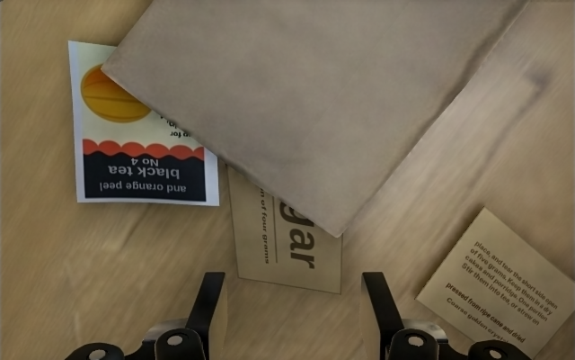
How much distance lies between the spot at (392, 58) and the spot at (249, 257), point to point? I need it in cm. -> approx 9.5 centimetres
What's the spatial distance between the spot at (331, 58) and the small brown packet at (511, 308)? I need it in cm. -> I'd say 12.6 centimetres.
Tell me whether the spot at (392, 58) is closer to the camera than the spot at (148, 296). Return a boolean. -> true
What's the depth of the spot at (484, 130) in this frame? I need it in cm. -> Estimated at 18.2 centimetres.
